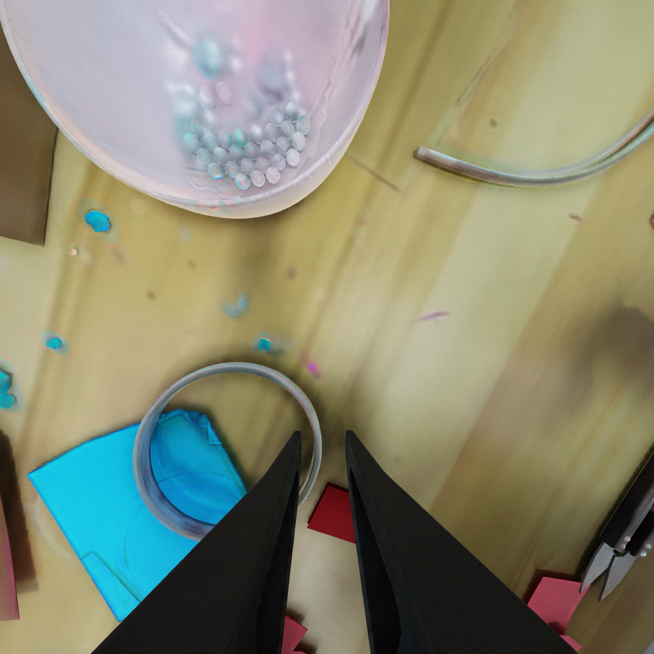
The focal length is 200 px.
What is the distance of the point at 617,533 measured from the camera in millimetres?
112

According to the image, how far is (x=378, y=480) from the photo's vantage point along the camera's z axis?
60mm

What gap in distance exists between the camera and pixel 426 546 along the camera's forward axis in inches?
1.58

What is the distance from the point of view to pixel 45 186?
8.2 centimetres

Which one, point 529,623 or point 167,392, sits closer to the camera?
point 529,623

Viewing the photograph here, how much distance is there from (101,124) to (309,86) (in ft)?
0.24

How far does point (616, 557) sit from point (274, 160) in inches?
10.81

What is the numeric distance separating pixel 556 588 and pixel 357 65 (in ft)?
0.90

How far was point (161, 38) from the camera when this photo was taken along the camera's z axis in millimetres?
69

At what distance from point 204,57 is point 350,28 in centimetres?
5.7

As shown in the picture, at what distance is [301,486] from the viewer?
0.321ft

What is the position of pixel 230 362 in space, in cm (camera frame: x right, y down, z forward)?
(-4.7, 1.7, 9.4)

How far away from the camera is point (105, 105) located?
0.06 m

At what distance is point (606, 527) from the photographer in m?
0.12

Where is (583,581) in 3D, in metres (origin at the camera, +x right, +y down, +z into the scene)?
(0.150, 0.150, 0.117)

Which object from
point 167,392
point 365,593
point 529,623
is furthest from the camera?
point 167,392

